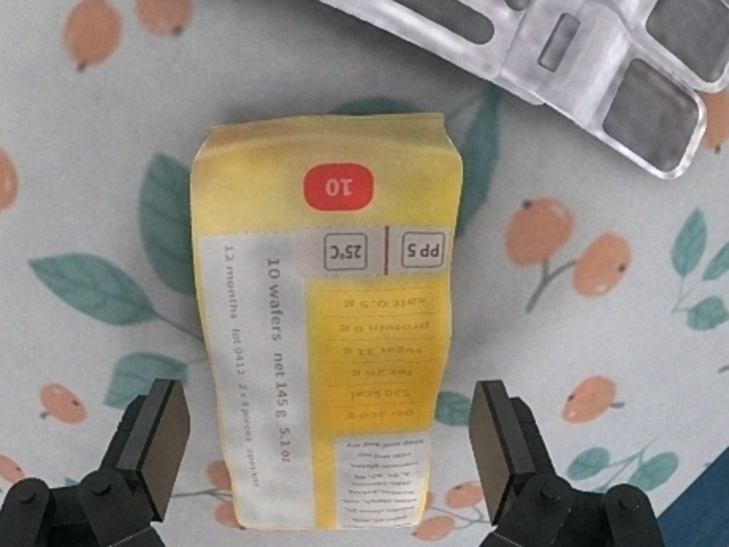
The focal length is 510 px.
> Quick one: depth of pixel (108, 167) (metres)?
0.138 metres
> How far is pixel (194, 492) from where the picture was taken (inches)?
8.2 inches
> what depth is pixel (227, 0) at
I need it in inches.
4.7 inches
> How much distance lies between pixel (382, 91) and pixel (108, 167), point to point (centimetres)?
8.5 centimetres
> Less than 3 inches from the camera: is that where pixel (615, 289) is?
no
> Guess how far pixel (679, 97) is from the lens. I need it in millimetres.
120 millimetres
